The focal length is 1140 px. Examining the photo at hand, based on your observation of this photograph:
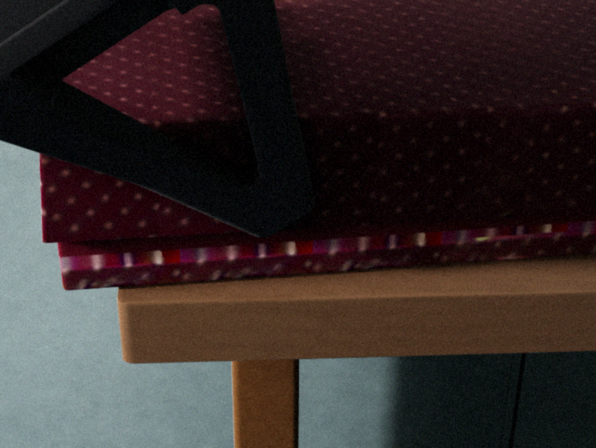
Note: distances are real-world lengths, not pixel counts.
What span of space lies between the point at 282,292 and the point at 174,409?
2.616ft

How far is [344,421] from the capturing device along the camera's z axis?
1.053m

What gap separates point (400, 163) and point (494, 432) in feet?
2.839

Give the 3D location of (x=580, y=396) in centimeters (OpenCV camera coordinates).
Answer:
(26.1, 15.9, 105.4)

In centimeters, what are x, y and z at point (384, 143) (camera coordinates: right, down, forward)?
(1.9, -1.7, 24.5)

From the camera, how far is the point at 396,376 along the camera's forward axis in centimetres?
102.8

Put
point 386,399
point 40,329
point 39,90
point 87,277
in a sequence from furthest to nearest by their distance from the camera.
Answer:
point 386,399
point 40,329
point 87,277
point 39,90

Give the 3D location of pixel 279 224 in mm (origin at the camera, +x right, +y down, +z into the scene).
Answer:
(-4, 0, 248)

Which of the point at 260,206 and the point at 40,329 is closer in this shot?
the point at 260,206

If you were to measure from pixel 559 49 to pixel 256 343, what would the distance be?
99mm

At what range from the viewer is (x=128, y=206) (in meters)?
0.245

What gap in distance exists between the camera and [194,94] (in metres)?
0.248

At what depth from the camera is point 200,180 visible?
9.24 inches

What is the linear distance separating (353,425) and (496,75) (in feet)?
2.718

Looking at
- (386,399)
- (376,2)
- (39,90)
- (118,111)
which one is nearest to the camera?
(39,90)

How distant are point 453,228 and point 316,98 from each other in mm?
45

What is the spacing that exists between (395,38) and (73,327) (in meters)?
0.747

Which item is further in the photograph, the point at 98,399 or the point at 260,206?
the point at 98,399

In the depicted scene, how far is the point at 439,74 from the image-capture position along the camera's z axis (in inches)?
10.15

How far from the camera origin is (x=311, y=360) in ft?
3.320

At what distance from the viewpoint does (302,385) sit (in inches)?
40.44

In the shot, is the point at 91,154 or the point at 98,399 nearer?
the point at 91,154

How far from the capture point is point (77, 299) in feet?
3.157
